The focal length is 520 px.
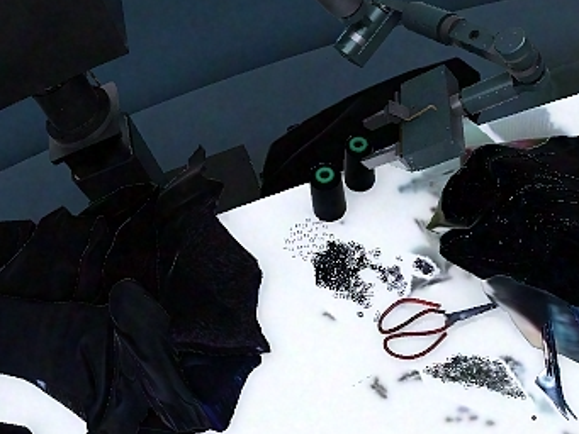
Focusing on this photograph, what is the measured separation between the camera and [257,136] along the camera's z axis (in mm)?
1993

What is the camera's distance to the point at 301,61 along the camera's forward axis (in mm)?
2167

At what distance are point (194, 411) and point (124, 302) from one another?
0.19 m

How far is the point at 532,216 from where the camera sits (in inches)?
30.13

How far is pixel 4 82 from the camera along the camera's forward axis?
707 millimetres

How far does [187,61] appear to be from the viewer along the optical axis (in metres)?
2.28

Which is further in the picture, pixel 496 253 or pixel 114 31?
pixel 496 253

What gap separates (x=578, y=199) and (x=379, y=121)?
0.37m

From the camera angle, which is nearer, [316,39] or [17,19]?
[17,19]

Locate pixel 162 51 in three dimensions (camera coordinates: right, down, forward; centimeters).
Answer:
(-60.5, -79.5, 235.1)

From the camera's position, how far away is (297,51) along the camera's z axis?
2.21m

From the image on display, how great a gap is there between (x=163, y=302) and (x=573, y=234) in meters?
0.66

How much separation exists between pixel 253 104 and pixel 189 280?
1390 mm

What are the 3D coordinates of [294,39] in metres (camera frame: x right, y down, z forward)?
(0.024, -0.799, 2.248)

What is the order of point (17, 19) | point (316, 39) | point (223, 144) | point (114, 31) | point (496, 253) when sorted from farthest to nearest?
point (316, 39) > point (223, 144) > point (496, 253) > point (114, 31) > point (17, 19)

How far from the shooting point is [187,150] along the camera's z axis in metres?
2.01

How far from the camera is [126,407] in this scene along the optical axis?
0.72 meters

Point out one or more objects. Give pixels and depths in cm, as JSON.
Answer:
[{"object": "black thread cone", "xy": [354, 182], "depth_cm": 90.6}, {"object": "black garment", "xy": [165, 290], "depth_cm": 81.9}]
